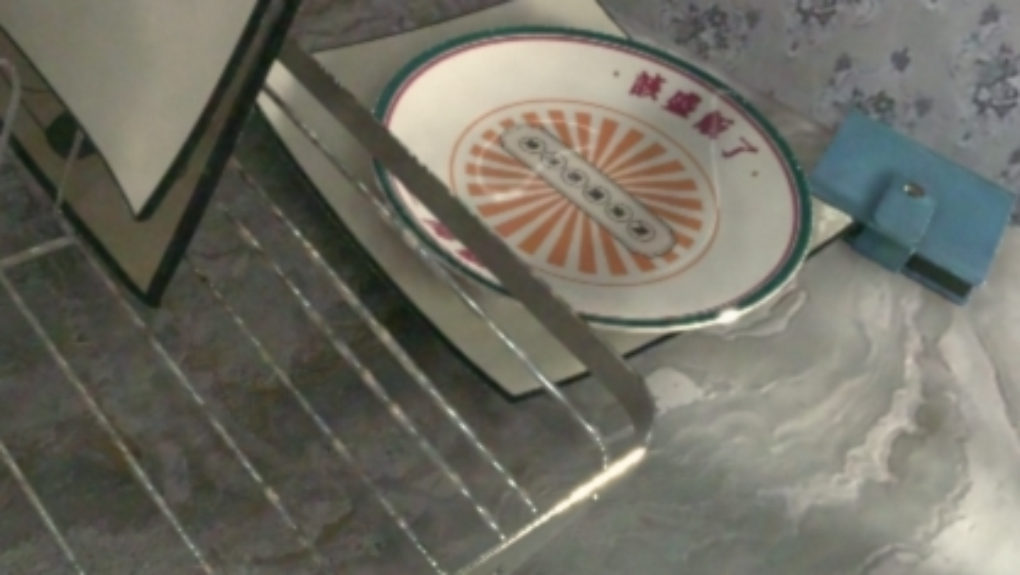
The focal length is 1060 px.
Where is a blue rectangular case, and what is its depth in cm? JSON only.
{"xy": [913, 182], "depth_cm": 54.0}
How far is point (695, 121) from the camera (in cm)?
52.6
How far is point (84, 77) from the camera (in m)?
0.33
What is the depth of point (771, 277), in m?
0.44
